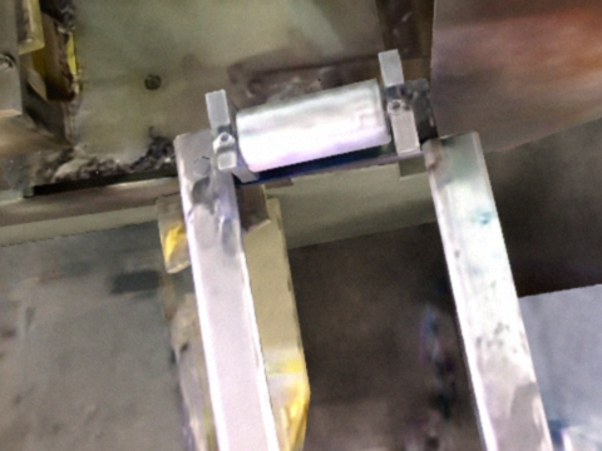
(1) Camera-to-metal rails at pixel [512, 430] range in centimetres? Number only.
Solution: 49.0
(2) Give me the depth of pixel [503, 370]. Measure in centimetres. Number only.
Solution: 50.0
(3) Could you check which is nearer to the camera, pixel [105, 431] or the silver roller at pixel [277, 130]?
Solution: silver roller at pixel [277, 130]
(4) How far is pixel [578, 43] to the silver roller at pixel [277, 130] in centimetres? Number only.
Solution: 24.9
(5) What distance separates pixel [296, 345] from the camera in centimetres? Number only.
Solution: 82.1
(6) what depth is pixel [578, 43] at
Measure in centimetres. Number only.
Solution: 52.0
(7) Q: distance between the metal rails at pixel [512, 430] and pixel [430, 196] in centimetres? Number only.
Solution: 57.8
(8) Identify whichever of pixel [146, 363] and pixel [430, 196] lies farther from the camera.
Solution: pixel [430, 196]
